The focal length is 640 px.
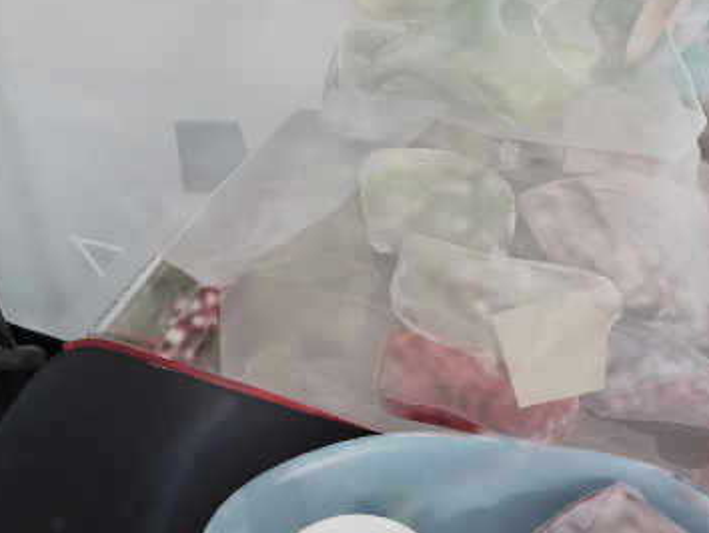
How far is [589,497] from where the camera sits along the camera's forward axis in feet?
0.429

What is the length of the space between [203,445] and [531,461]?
91 millimetres

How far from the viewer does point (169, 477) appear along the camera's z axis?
165mm

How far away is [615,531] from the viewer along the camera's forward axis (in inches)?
4.80

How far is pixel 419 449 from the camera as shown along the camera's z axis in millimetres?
144

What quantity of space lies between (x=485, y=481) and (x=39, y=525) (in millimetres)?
120

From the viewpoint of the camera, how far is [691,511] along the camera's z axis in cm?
12.9

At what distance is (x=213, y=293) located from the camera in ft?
0.727

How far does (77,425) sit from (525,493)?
0.130 metres

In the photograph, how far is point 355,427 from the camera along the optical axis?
180mm

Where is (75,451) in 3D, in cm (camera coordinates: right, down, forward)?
(-8.2, 5.2, 17.0)

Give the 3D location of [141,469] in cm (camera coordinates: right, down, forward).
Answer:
(-6.0, 5.6, 16.6)

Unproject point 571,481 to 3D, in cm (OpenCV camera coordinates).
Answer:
(5.3, 5.1, 14.2)

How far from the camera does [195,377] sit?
0.634 ft

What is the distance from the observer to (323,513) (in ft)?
0.467
